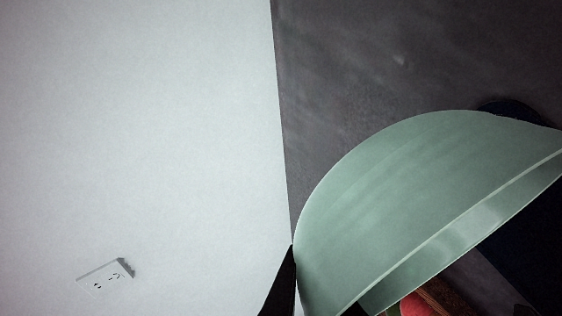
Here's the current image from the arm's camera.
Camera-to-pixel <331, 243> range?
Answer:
~3.3 inches
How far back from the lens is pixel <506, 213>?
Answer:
~5.7 inches
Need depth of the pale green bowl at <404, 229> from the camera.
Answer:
~2.7 inches
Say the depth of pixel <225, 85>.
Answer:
~20.8 inches
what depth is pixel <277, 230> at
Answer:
~35.8 inches
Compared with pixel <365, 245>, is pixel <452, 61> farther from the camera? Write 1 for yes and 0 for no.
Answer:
1
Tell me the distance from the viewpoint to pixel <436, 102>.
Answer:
~11.8 inches
